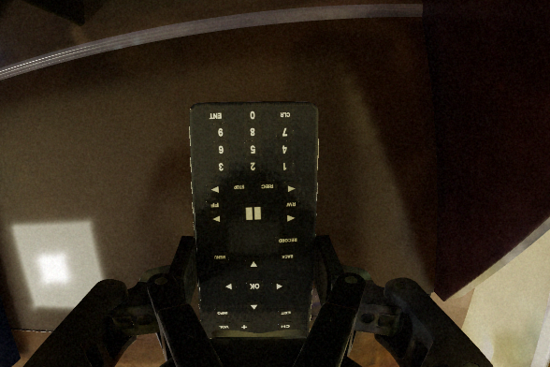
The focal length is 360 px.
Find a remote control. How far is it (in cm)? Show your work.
Pixel: (256, 285)
Edges: (192, 219), (316, 218)
Apparent size = √((316 − 192)² + (219 − 218)²) = 124 px
Real size ≈ 5.6 cm
Distance from the camera = focal length × real size ÷ apparent size = 360 × 5.6 ÷ 124 = 16.3 cm
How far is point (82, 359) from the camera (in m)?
0.09
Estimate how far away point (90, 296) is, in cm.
11.9
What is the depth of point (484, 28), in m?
0.16
